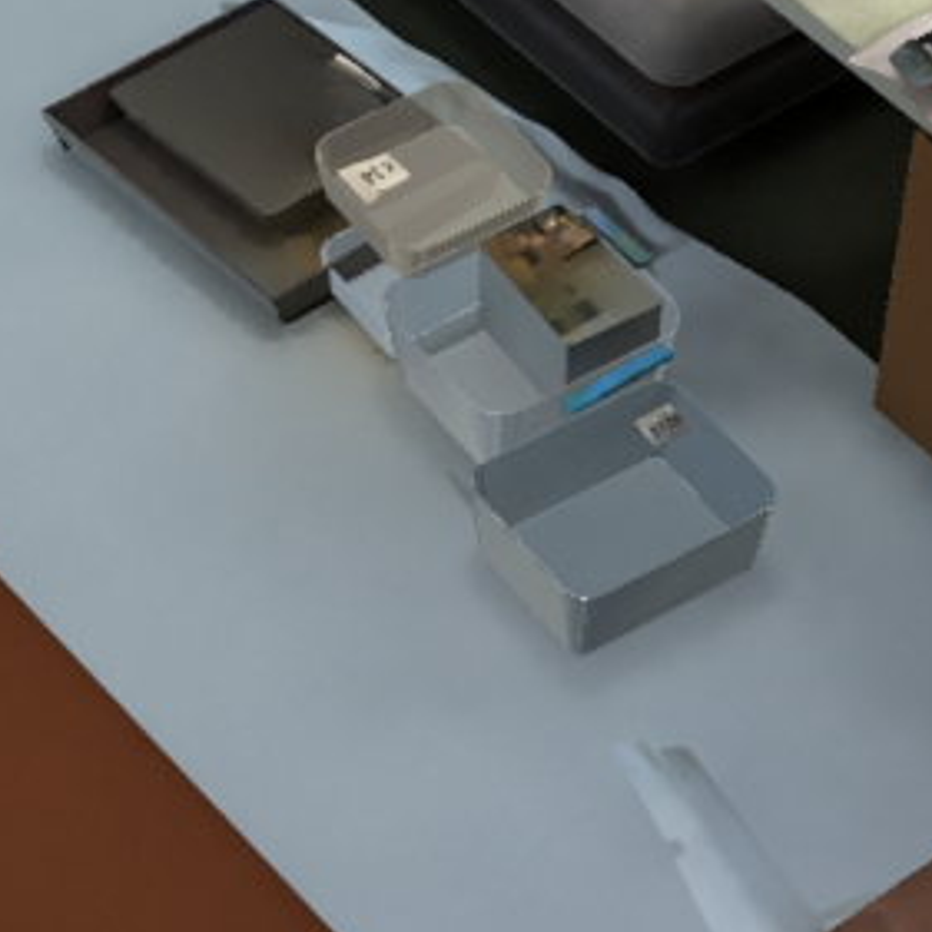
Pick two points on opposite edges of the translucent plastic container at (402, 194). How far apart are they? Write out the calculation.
Actual size ~ 15.7 cm
Edges: (345, 215), (516, 129)
Apparent size = sqrt((516 - 345)**2 + (215 - 129)**2) = 191 px
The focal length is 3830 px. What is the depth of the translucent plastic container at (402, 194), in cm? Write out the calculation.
Distance = focal length * actual size / apparent size = 3830 * 15.7 / 191 = 314.8 cm
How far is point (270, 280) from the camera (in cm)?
299.6
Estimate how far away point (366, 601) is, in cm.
277.9
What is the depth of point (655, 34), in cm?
300.3
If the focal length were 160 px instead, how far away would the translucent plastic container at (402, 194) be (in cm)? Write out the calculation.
Distance = focal length * actual size / apparent size = 160 * 15.7 / 191 = 13.2 cm
